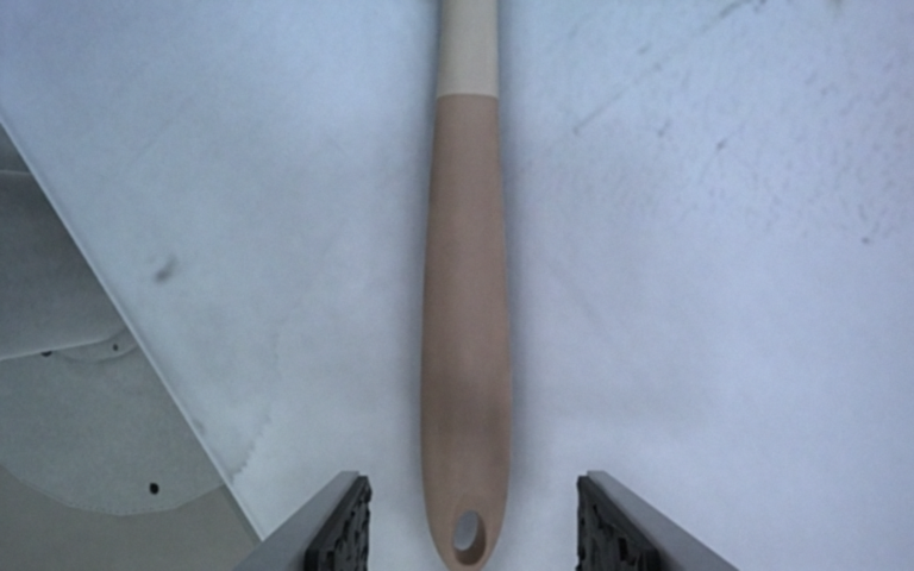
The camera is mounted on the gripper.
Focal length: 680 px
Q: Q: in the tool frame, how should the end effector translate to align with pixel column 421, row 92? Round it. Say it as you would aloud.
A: Zero inches to the left, then four inches up.
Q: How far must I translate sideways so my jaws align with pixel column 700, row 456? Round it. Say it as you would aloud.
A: Two inches to the right.
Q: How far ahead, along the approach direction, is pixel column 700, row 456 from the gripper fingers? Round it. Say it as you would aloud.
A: One inch.
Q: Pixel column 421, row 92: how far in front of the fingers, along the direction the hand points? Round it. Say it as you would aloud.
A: One inch.
